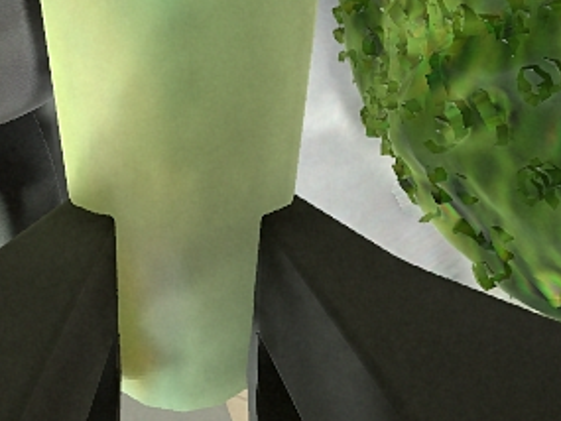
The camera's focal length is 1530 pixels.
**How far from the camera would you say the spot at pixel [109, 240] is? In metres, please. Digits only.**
0.106

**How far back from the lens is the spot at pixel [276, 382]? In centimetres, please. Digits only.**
12.0

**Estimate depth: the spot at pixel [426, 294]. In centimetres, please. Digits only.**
8.7

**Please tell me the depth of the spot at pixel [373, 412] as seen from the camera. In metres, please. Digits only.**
0.072

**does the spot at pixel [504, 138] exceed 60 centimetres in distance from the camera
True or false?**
False.

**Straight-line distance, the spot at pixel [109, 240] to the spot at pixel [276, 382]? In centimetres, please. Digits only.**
2.1

